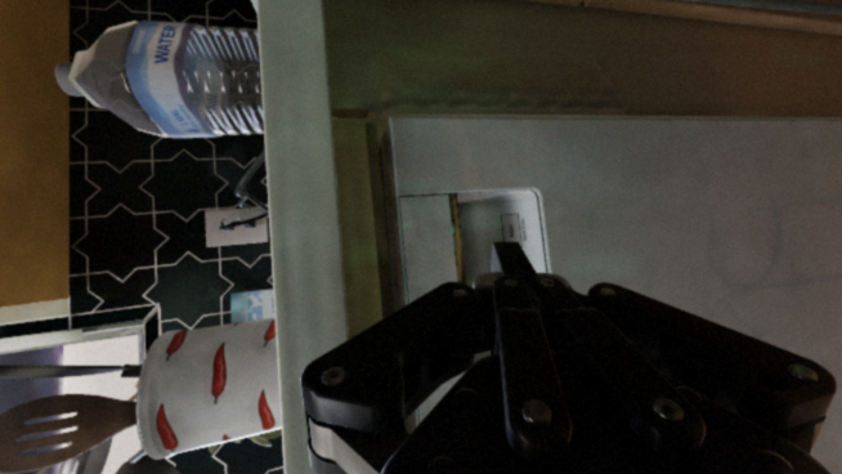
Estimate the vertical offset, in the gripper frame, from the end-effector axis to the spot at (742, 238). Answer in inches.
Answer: down by 2
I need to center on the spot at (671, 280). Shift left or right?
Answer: right
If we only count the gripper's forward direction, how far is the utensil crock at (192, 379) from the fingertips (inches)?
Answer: 7
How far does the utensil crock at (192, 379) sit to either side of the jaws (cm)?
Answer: left by 30
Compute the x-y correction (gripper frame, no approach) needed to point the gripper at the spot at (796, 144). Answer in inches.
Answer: right by 12, then up by 1
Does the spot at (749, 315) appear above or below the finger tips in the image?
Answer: below
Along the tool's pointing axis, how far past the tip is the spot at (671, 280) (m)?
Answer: 0.10
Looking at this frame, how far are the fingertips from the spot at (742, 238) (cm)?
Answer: 27
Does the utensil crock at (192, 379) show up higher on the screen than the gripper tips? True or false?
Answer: false
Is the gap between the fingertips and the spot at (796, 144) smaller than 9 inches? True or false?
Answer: false
